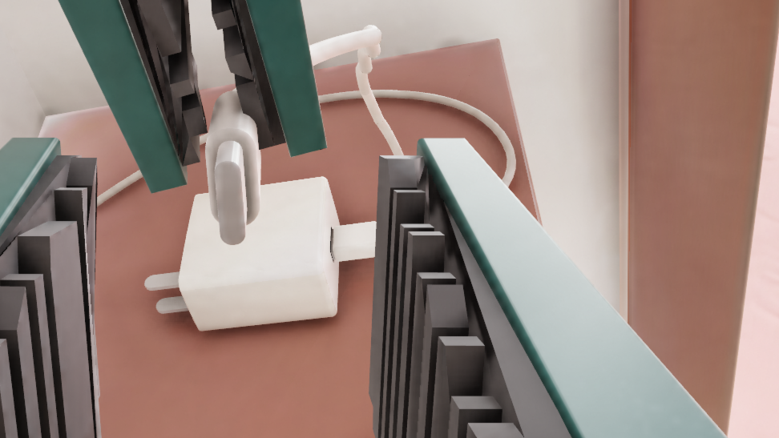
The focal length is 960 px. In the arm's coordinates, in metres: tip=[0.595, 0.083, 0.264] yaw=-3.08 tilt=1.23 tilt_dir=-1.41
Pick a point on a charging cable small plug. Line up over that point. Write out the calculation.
Charging cable small plug: at (239, 174)
Spot straight below the gripper: below the image
Offset right in the image ≈ 0.001 m
Offset up in the image ≈ 0.008 m
Image right, in the arm's axes = (cos(yaw), sin(yaw)) = (cos(-3.08), sin(-3.08)) = (-0.998, -0.062)
Image up, in the arm's axes = (-sin(yaw), cos(yaw)) = (0.062, -0.998)
Move = offset right × image right + offset up × image up = 0.001 × (-0.998, -0.062) + 0.008 × (0.062, -0.998) = (-0.001, -0.008) m
Goal = tip + move = (0.595, 0.083) + (-0.001, -0.008) = (0.594, 0.075) m
Distance to move = √((-0.001)² + (-0.008)²) = 0.008 m
Lined up before moving (within 0.02 m)? 0.008 < 0.02, so yes
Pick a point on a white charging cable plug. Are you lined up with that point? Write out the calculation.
White charging cable plug: at (363, 236)
Spot straight below the gripper: below the image
Offset right in the image ≈ -0.006 m
Offset up in the image ≈ 0.190 m
Image right, in the arm's axes = (cos(yaw), sin(yaw)) = (cos(-3.08), sin(-3.08)) = (-0.998, -0.062)
Image up, in the arm's axes = (-sin(yaw), cos(yaw)) = (0.062, -0.998)
Move = offset right × image right + offset up × image up = -0.006 × (-0.998, -0.062) + 0.190 × (0.062, -0.998) = (0.018, -0.189) m
Goal = tip + move = (0.595, 0.083) + (0.018, -0.189) = (0.613, -0.106) m
Distance to move = √(0.018² + (-0.189)²) = 0.190 m
Lined up (within 0.02 m)? 0.190 ≥ 0.02, so no
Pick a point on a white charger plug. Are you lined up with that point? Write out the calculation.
White charger plug: at (300, 228)
Spot straight below the gripper: below the image
Offset right in the image ≈ -0.026 m
Offset up in the image ≈ 0.188 m
Image right, in the arm's axes = (cos(yaw), sin(yaw)) = (cos(-3.08), sin(-3.08)) = (-0.998, -0.062)
Image up, in the arm's axes = (-sin(yaw), cos(yaw)) = (0.062, -0.998)
Move = offset right × image right + offset up × image up = -0.026 × (-0.998, -0.062) + 0.188 × (0.062, -0.998) = (0.038, -0.186) m
Goal = tip + move = (0.595, 0.083) + (0.038, -0.186) = (0.633, -0.103) m
Distance to move = √(0.038² + (-0.186)²) = 0.190 m
Lined up (within 0.02 m)? 0.190 ≥ 0.02, so no
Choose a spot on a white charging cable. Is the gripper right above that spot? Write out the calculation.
White charging cable: at (328, 48)
Spot straight below the gripper: below the image
Offset right in the image ≈ 0.006 m
Offset up in the image ≈ 0.083 m
Image right, in the arm's axes = (cos(yaw), sin(yaw)) = (cos(-3.08), sin(-3.08)) = (-0.998, -0.062)
Image up, in the arm's axes = (-sin(yaw), cos(yaw)) = (0.062, -0.998)
Move = offset right × image right + offset up × image up = 0.006 × (-0.998, -0.062) + 0.083 × (0.062, -0.998) = (-0.001, -0.083) m
Goal = tip + move = (0.595, 0.083) + (-0.001, -0.083) = (0.594, 0.000) m
Distance to move = √((-0.001)² + (-0.083)²) = 0.083 m
Lined up (within 0.02 m)? 0.083 ≥ 0.02, so no
